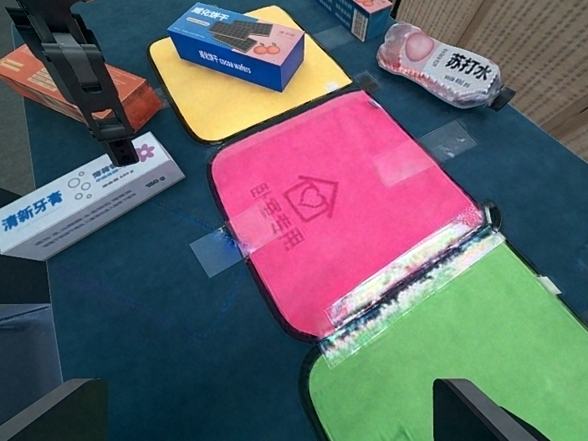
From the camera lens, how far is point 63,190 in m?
0.241

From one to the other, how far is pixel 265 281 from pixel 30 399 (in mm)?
404

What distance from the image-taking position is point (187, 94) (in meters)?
0.352

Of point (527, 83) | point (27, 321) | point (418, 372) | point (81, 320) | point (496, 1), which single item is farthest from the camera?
point (496, 1)

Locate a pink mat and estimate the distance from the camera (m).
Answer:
[314, 220], 0.265 m

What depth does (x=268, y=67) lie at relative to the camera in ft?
1.053

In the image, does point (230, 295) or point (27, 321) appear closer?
point (230, 295)

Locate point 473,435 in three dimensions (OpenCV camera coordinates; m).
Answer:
(0.037, 0.044, 0.041)

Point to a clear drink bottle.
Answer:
(478,82)

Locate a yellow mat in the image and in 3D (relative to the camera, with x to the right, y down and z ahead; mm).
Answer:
(224, 106), at (-113, -188, 341)

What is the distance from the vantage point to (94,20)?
439mm

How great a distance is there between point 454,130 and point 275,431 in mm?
454

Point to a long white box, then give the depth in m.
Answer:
[21, 234], 0.223 m

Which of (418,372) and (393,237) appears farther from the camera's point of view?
(393,237)

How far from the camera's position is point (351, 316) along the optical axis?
0.223m

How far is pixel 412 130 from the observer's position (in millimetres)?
323

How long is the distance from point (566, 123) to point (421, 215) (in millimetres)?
643

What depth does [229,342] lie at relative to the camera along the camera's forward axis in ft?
0.718

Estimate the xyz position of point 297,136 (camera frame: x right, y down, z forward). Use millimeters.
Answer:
(6, -129, 317)

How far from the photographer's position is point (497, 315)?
22.2 cm

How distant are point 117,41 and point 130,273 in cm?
47.4
